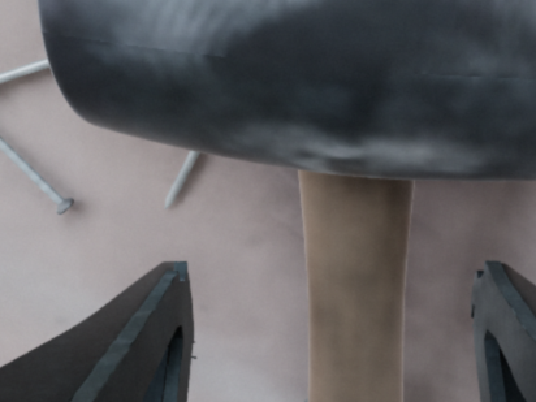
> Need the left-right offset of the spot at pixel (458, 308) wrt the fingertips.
With respect to the gripper tips, the lateral displacement of the spot at pixel (458, 308) is 29 mm to the right.
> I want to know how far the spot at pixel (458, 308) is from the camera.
The distance from the camera to the spot at pixel (458, 308) comes out to 190 mm.
